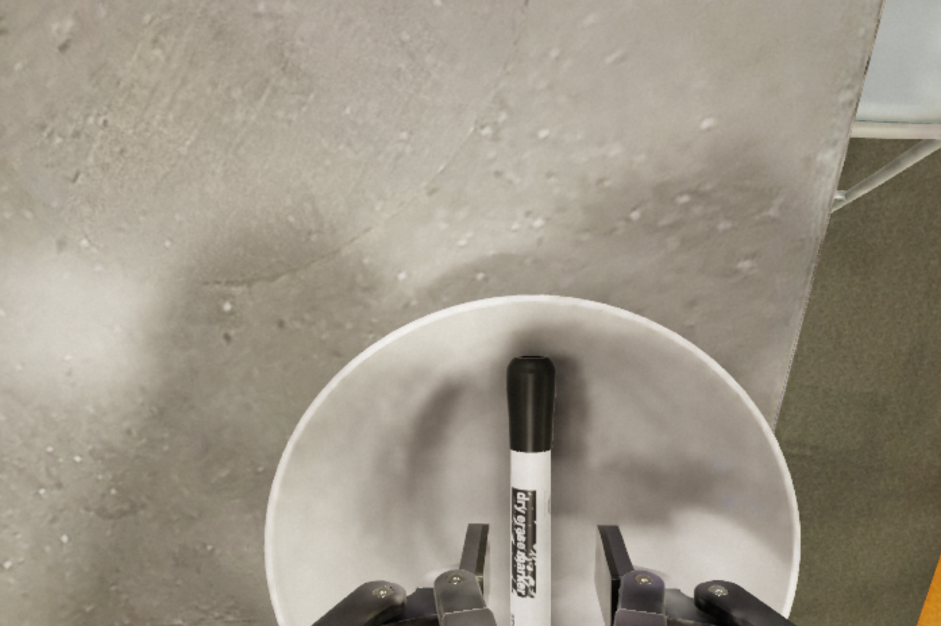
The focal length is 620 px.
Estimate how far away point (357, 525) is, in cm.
24.3
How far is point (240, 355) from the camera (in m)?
0.252
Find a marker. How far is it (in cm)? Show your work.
Location: (529, 526)
Opposite edges: (510, 553), (550, 553)
Size in the image = 550 - 510 = 40 px
Physical size ≈ 1.5 cm
Depth = focal length * physical size / size in the image = 620 * 1.5 / 40 = 23.2 cm
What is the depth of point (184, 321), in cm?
25.0
